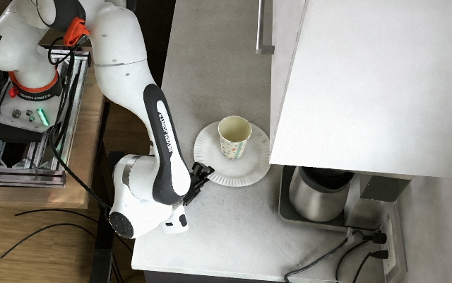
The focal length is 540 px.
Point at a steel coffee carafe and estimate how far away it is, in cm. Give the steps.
Position in the image: (313, 199)
Edge pixels: (288, 191), (347, 198)
Size in pixels = √((347 - 288)² + (198 - 191)²) = 59 px
Physical size ≈ 14.7 cm
Distance = focal length × physical size / size in pixels = 540 × 14.7 / 59 = 134.5 cm
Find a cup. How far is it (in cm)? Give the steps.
Position in the image: (235, 141)
Edge pixels: (232, 116), (239, 157)
Size in pixels = √((239 - 232)² + (157 - 116)²) = 42 px
Physical size ≈ 12.0 cm
Distance = focal length × physical size / size in pixels = 540 × 12.0 / 42 = 154.3 cm
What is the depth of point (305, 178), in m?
1.27
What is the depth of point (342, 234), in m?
1.41
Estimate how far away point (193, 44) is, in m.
1.75
